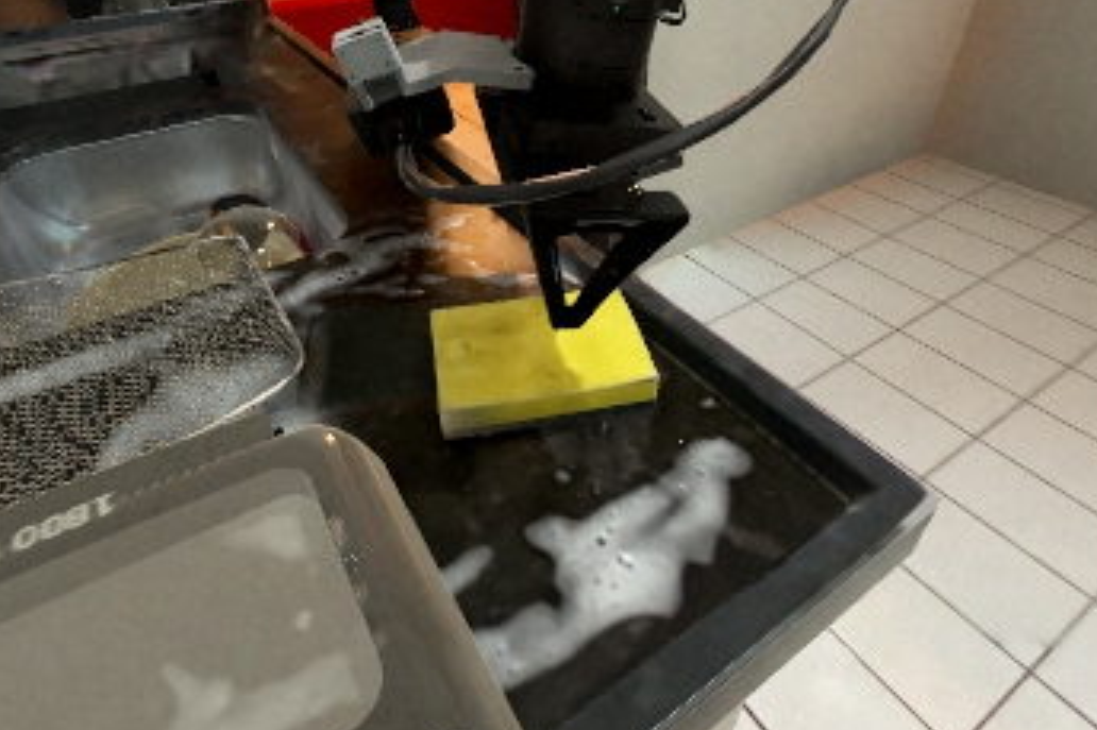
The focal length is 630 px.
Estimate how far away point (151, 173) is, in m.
0.78
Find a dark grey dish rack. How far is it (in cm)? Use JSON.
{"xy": [90, 62], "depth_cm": 72.1}
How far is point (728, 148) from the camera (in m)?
1.90
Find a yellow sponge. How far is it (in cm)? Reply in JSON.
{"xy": [511, 352], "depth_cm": 34.6}
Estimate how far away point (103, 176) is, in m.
0.75
